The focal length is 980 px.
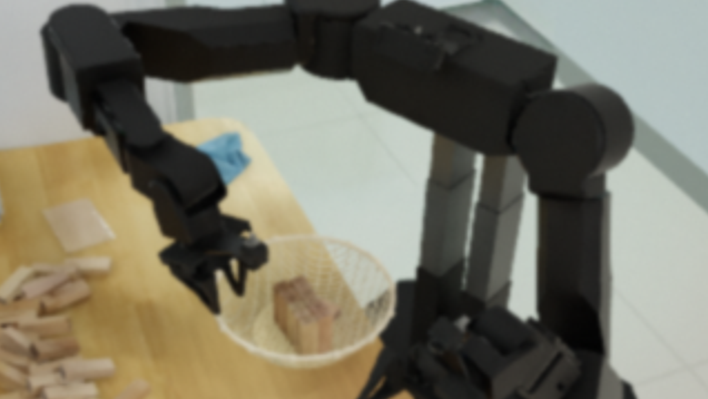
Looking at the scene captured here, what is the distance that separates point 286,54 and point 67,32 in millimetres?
296

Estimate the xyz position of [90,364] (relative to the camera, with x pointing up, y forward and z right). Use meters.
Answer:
(-0.212, 1.260, -0.339)

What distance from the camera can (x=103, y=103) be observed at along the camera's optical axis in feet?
3.993

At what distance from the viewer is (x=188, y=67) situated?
1.384 m

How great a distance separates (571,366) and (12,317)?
74.7 cm

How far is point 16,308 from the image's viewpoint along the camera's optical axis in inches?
53.27

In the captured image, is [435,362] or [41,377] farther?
[41,377]

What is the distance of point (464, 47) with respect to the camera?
51.19 inches

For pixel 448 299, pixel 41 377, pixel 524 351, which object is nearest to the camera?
pixel 524 351

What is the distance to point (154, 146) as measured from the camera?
1146 mm

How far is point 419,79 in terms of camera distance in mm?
1320

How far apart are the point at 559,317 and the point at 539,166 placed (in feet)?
0.696

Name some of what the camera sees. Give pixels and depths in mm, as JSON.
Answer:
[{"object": "cream basket", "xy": [268, 333], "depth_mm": 1341}]

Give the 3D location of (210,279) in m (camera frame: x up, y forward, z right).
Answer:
(-0.095, 1.167, -0.170)

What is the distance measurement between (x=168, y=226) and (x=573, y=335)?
1.823 ft

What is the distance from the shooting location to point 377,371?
3.390ft

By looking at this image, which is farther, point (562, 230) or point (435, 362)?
point (562, 230)

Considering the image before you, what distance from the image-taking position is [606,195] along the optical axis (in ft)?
4.115
